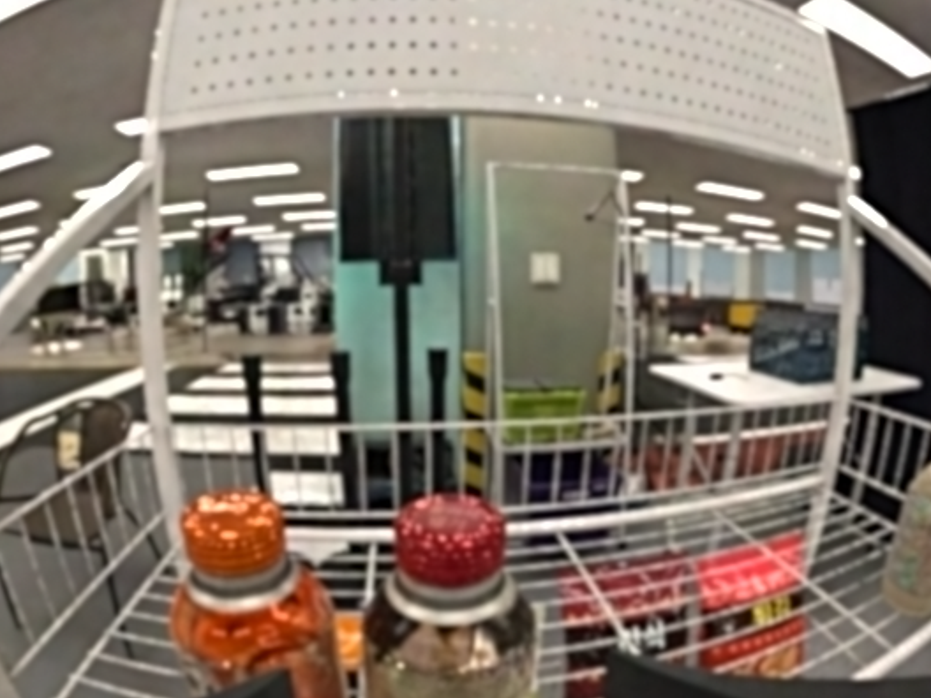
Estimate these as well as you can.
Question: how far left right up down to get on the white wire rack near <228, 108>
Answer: That's 15.9 centimeters left and 27.3 centimeters up.

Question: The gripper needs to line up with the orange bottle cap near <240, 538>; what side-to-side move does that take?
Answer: Close to 6.4 centimeters left.

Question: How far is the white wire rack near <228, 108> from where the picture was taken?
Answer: 31.4 centimeters, roughly.

